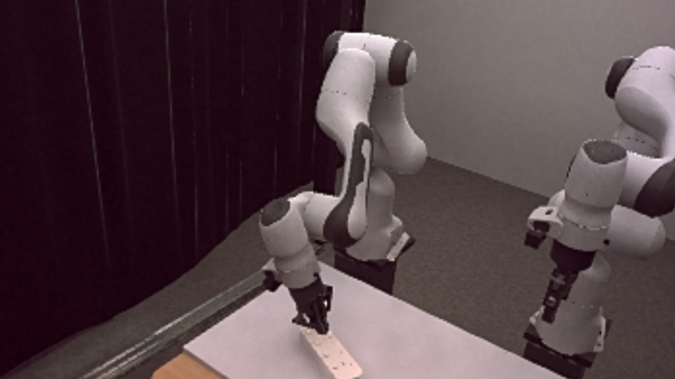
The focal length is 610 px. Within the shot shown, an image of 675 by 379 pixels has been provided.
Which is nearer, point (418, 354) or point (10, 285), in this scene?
point (418, 354)

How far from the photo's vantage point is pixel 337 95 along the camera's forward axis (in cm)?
127.9

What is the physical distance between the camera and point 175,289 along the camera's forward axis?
2726mm

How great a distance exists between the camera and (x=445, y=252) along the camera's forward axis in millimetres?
3184

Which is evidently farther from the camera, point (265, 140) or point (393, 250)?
point (265, 140)

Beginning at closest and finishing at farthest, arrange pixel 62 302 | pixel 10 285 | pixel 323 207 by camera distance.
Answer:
pixel 323 207 → pixel 10 285 → pixel 62 302

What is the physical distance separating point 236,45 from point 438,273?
4.730 ft

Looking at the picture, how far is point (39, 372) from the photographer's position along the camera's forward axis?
2227 millimetres

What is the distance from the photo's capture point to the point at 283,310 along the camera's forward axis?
5.138 feet

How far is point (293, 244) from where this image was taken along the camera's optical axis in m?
1.218

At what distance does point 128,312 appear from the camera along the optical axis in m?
2.562

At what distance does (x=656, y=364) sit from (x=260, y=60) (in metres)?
2.239

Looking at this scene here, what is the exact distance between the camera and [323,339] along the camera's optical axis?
1.436 m

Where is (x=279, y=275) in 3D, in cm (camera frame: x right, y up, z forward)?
(-12.2, -18.1, 127.9)

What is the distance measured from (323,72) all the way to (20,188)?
1295mm

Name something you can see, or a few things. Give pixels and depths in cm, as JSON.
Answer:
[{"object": "white power strip", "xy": [327, 358], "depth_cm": 137.6}]

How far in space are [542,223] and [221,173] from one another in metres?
2.042

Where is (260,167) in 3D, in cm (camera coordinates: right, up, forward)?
(-41.5, 11.8, 328.1)
